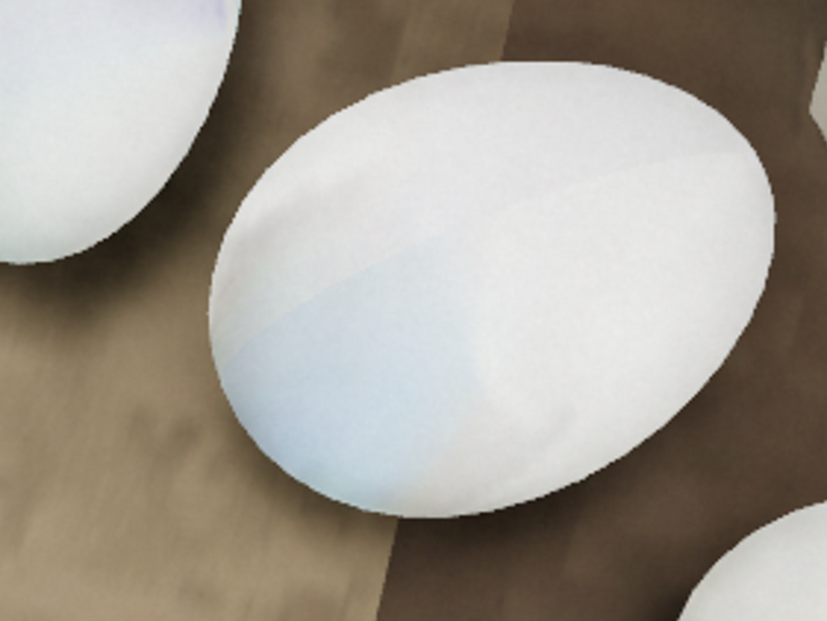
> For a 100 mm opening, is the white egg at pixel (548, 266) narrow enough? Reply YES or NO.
YES
